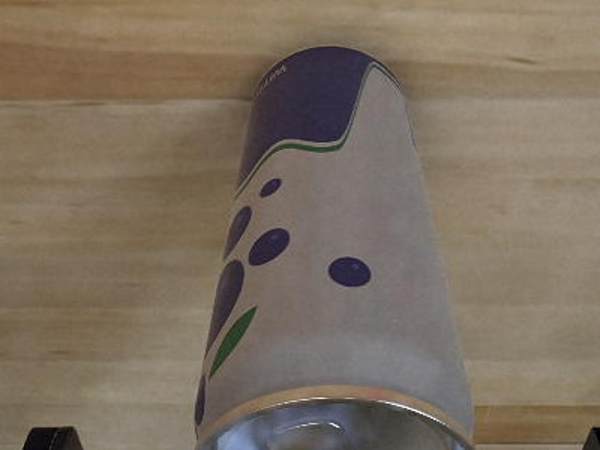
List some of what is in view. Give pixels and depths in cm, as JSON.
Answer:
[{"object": "can", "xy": [344, 350], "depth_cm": 10.5}]

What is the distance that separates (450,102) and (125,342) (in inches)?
7.12

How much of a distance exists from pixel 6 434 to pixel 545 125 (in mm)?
305

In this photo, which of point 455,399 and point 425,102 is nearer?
point 455,399

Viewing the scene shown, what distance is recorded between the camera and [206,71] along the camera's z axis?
0.211 m

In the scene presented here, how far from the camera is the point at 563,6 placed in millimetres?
194

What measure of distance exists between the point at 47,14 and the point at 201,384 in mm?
139

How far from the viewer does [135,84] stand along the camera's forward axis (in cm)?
21.5

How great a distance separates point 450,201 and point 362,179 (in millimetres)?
108

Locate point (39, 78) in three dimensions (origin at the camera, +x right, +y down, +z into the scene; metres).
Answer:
(-0.086, -0.049, 0.215)

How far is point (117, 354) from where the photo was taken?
302mm

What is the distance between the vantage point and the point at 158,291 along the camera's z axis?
0.905 ft

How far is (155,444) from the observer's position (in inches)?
13.70

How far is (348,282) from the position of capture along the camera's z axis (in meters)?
0.116

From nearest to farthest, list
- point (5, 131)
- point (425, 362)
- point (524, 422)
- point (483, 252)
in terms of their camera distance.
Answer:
point (425, 362), point (5, 131), point (483, 252), point (524, 422)

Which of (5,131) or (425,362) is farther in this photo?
(5,131)

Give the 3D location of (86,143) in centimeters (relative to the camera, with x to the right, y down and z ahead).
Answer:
(-7.6, -2.9, 23.0)

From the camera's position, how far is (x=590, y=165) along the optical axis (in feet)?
0.753
